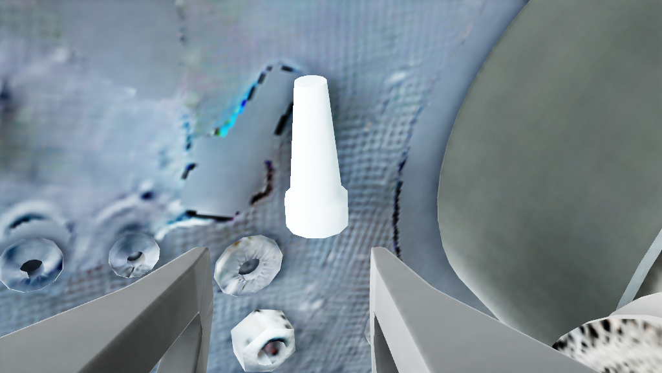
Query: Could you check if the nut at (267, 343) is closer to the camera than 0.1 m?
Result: nope
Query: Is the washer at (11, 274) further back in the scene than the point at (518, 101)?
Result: nope
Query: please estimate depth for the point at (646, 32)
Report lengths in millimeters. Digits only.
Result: 182
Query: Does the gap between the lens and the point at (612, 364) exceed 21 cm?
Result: nope
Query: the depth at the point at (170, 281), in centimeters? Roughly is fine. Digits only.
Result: 13
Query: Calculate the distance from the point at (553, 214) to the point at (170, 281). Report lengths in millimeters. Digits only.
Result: 101
